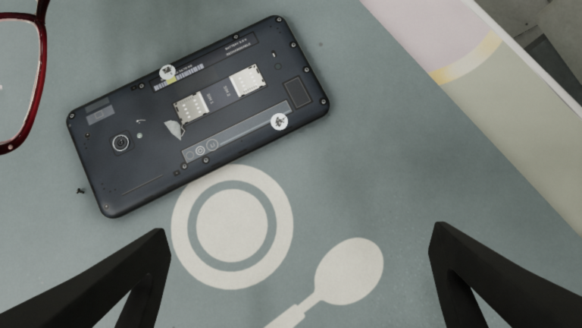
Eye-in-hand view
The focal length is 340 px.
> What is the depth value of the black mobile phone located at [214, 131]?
Around 207 millimetres.
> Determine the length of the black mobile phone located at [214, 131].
Best guess, 150 millimetres.
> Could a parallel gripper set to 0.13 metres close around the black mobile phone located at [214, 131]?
Yes.
